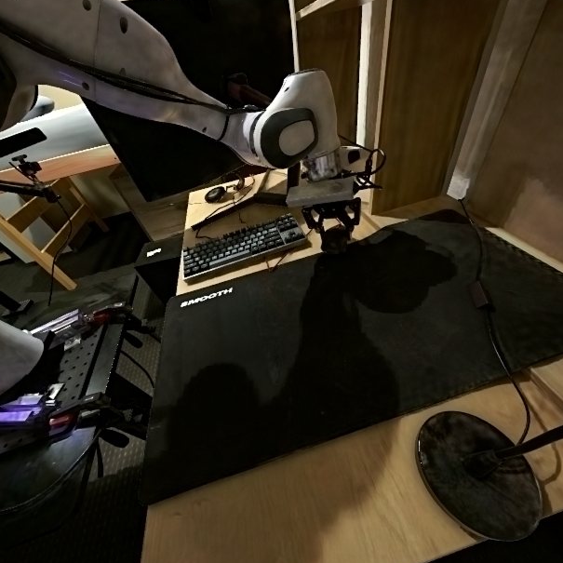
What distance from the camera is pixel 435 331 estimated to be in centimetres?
42.5

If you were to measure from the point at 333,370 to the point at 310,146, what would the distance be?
1.292 feet

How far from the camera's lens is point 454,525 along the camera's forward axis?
27.1 centimetres

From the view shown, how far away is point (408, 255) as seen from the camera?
0.548 m

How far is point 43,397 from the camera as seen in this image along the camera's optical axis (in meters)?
0.455

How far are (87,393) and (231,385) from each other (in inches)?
12.91

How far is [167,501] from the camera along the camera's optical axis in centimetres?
33.2

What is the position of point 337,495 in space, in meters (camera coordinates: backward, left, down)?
(-0.305, -0.070, 0.268)

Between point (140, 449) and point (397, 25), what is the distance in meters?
1.629

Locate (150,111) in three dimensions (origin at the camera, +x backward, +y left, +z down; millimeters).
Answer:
(-312, 175, -228)

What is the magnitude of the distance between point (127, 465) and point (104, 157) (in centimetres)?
172.6

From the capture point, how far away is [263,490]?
321 millimetres

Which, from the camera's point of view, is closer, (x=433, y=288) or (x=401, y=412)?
(x=401, y=412)

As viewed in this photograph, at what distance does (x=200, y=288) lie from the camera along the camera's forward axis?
626mm

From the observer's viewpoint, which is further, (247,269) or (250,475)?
(247,269)

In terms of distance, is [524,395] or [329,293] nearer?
[524,395]

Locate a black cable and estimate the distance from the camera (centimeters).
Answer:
[480, 293], 42.6 centimeters

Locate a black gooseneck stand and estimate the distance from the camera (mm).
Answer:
(443, 447), 303 mm

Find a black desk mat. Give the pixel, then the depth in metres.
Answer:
(346, 320), 0.476 metres

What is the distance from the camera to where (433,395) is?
1.180 feet
